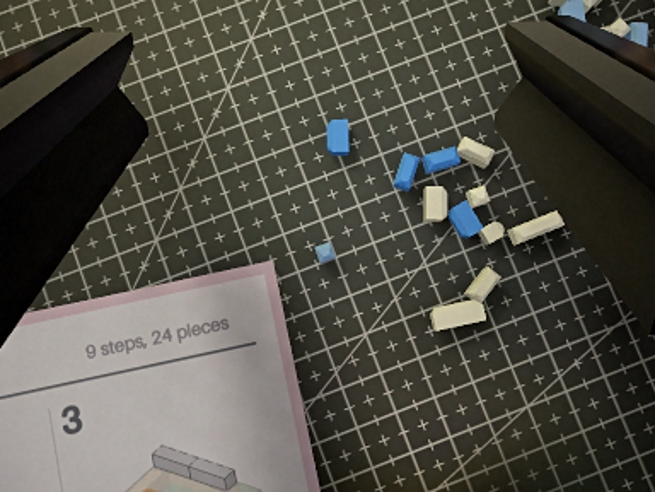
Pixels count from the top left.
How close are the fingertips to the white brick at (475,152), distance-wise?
Around 0.046 m to the white brick at (475,152).
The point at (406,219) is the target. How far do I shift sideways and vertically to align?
Needs 0.022 m right and 0.039 m down to point at the point at (406,219).
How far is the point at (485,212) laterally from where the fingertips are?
Just about 0.041 m right.
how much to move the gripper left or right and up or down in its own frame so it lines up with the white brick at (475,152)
To center the white brick at (475,152) on the tool axis, the gripper moves 0.038 m right and 0.023 m down.
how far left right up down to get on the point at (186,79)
Slide 0.034 m left and 0.010 m down.
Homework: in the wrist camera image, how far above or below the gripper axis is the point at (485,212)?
You need 0.037 m down.
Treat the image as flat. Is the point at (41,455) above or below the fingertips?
The point at (41,455) appears below the fingertips in the image.
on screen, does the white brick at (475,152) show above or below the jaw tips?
The white brick at (475,152) appears below the jaw tips in the picture.
